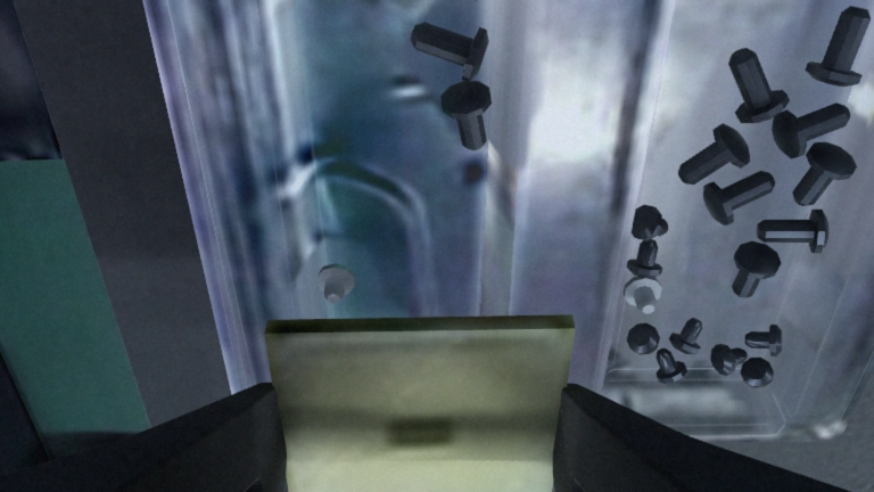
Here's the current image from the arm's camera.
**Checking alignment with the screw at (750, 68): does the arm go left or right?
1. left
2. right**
2. right

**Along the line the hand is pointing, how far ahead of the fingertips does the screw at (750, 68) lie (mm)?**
13 millimetres.

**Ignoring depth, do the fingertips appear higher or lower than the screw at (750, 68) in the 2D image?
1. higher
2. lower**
2. lower

